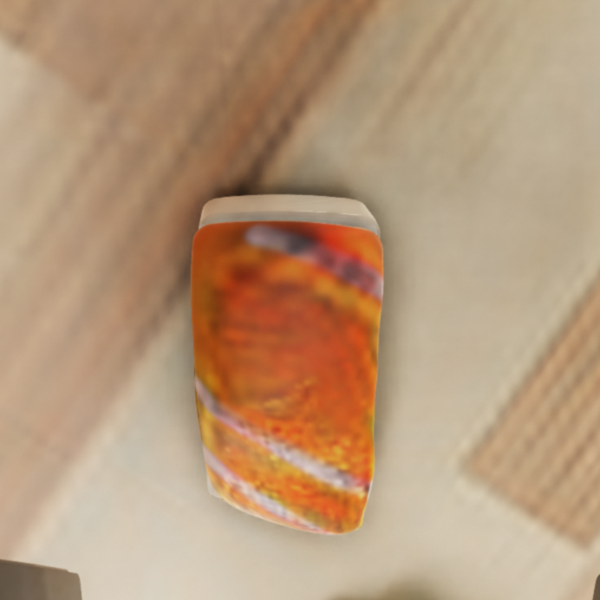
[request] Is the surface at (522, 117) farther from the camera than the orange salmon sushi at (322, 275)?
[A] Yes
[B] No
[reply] [A] Yes
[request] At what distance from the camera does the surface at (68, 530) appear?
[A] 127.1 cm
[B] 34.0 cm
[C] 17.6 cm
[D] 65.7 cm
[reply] [C] 17.6 cm
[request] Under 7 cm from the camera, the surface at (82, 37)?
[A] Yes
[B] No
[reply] [B] No
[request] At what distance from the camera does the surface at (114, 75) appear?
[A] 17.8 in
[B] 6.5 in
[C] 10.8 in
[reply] [B] 6.5 in
